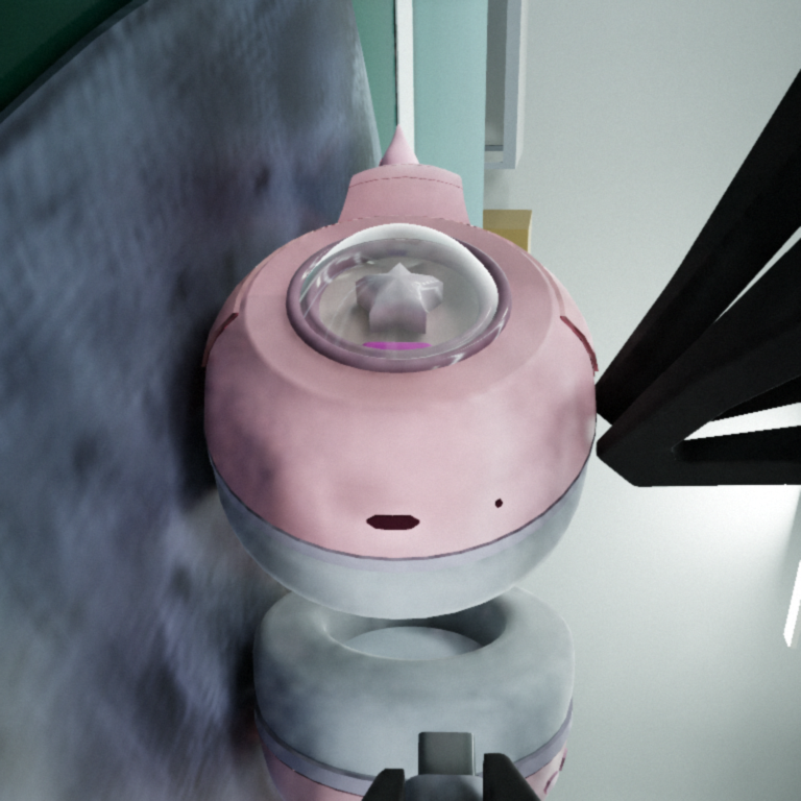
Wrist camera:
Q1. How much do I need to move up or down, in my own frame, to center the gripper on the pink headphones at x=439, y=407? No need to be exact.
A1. Up 4 cm

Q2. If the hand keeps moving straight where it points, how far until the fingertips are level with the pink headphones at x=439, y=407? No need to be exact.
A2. 4 cm

